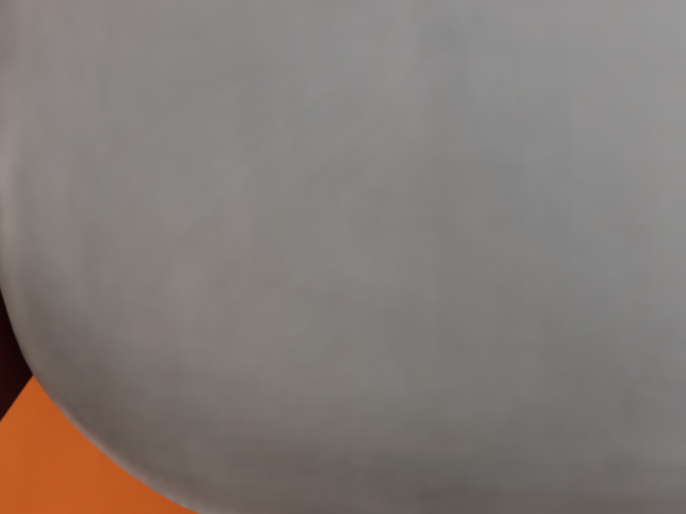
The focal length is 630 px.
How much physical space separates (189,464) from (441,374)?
0.78 inches

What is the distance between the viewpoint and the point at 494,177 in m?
0.037

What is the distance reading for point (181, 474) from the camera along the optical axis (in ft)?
0.157

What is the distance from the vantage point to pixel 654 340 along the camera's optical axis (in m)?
0.037

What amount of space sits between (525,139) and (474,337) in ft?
0.041

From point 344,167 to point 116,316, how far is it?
19 millimetres

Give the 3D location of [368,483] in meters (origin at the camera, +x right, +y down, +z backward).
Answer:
(0.002, 0.015, -0.043)

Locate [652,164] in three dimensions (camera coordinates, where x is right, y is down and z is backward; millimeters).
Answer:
(18, -6, -36)

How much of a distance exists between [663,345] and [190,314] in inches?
1.19

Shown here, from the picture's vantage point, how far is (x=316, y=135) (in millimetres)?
40

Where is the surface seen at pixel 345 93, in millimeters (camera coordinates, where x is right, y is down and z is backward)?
(0, -10, -39)

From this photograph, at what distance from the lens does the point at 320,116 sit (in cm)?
3.9

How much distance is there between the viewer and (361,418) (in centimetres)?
4.2

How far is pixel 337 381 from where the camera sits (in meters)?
0.041

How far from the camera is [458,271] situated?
3.8cm

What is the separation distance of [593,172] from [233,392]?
27 mm

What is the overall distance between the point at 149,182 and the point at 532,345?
0.027 meters

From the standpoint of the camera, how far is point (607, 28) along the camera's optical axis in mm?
36
